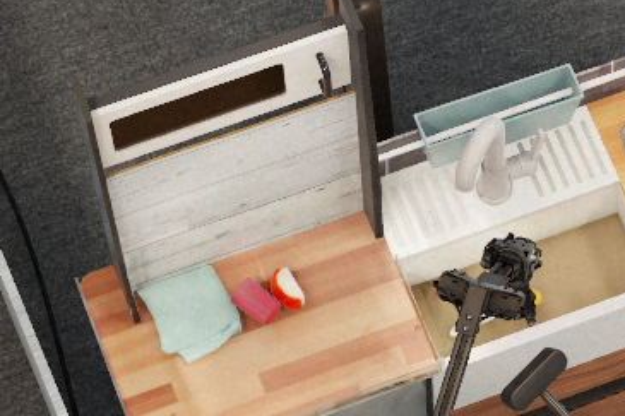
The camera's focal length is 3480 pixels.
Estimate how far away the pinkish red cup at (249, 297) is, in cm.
446.3
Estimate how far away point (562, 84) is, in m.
4.526
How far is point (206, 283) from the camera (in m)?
4.491
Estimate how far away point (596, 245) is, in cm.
464.0
